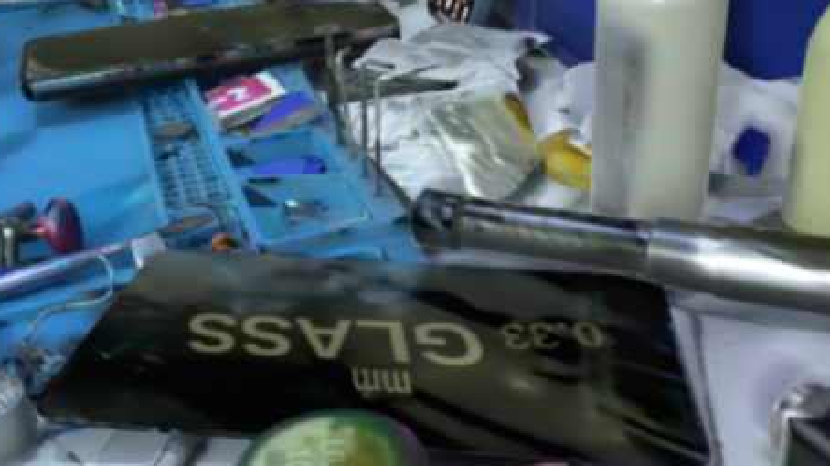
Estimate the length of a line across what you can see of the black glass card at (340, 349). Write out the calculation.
True size ≈ 14.8 cm
Edges: (91, 330), (689, 376)
Size in pixels = √((689 - 91)² + (376 - 330)²) = 600 px
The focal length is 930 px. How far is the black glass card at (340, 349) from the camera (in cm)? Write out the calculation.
Depth = focal length · true size / size in pixels = 930 · 14.8 / 600 = 22.9 cm
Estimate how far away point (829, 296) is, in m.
0.234
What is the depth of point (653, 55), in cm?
23.8
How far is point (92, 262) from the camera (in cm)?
27.7
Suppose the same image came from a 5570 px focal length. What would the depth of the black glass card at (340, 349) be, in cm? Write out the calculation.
Depth = focal length · true size / size in pixels = 5570 · 14.8 / 600 = 137.4 cm
